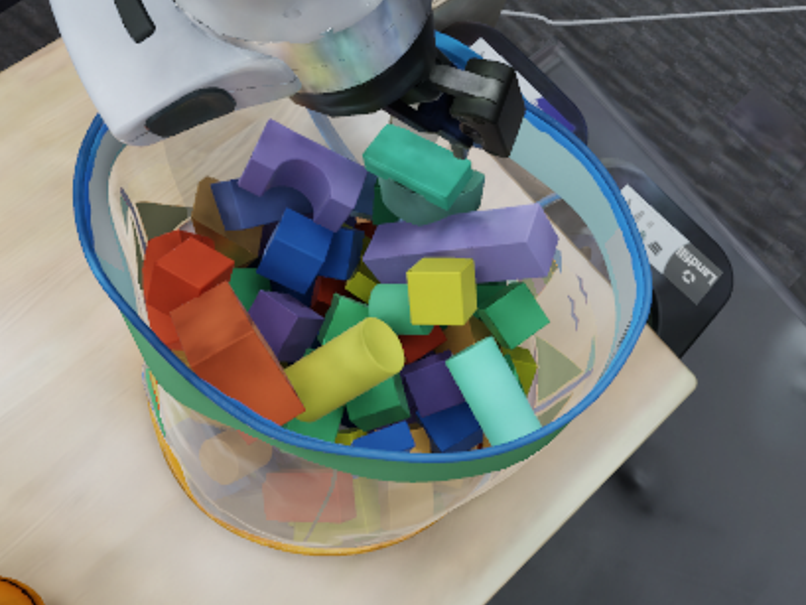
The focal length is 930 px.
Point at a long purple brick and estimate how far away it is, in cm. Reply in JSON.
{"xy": [521, 235], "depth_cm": 59.5}
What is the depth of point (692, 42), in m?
2.152
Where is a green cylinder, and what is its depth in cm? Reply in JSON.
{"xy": [471, 367], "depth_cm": 60.8}
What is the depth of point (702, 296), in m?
1.400
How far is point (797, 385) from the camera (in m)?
1.997
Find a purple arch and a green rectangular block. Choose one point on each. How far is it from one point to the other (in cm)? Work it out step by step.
Purple arch: pixel (330, 168), depth ≈ 62.2 cm
Green rectangular block: pixel (410, 170), depth ≈ 61.3 cm
Offset in the image plane ≈ 5.6 cm
Depth offset = 62.2 - 61.3 = 0.9 cm
Distance = sqrt(offset in the image plane^2 + depth offset^2) = sqrt(5.6^2 + 0.9^2) = 5.7 cm
